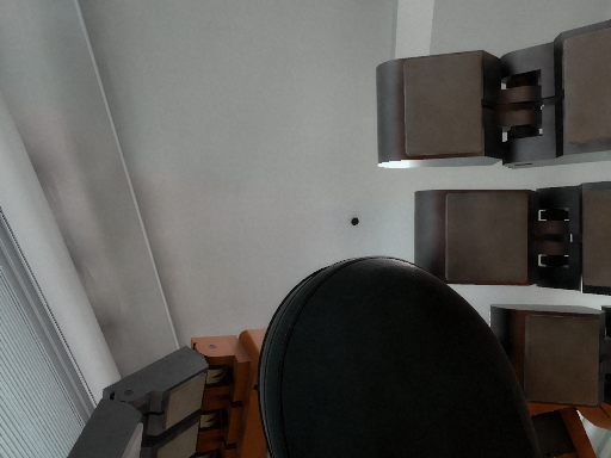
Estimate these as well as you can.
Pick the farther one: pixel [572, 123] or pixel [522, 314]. Pixel [522, 314] is farther.
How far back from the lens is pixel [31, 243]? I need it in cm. Somewhere near 170.6 centimeters.
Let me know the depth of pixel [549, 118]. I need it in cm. It's 12.7 centimeters away.
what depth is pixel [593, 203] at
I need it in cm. About 13.0 centimeters.
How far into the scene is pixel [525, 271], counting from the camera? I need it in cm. Looks like 13.8 centimeters.
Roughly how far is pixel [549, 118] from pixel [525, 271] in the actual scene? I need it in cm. Around 4.3 centimeters.
